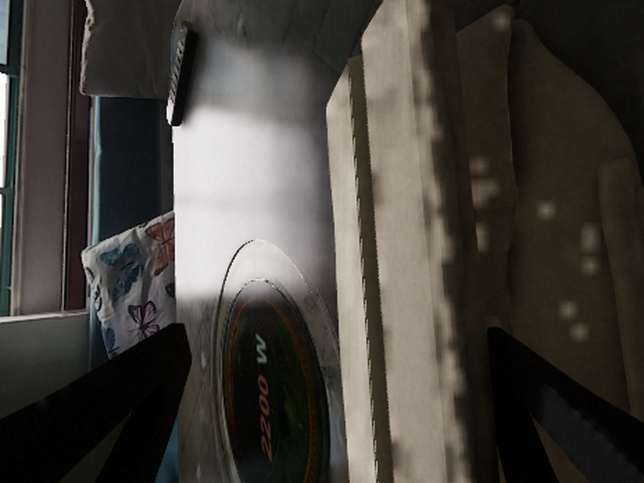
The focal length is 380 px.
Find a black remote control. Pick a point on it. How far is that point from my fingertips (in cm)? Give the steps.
Where the fingertips would meet: pixel (340, 342), depth ~ 10.4 cm
Black remote control: pixel (188, 31), depth ~ 52.9 cm
Forward = object depth - fingertip depth = 52.9 - 10.4 = 42.5 cm
Right of the fingertips ~ -24.8 cm
Down from the fingertips ~ -29.5 cm
Distance = sqrt(forward**2 + right**2 + down**2) = sqrt(42.5**2 + (-24.8)**2 + (-29.5)**2) = 57.4 cm
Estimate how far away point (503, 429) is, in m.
0.092
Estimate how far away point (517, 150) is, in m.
0.155
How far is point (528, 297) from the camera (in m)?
0.150
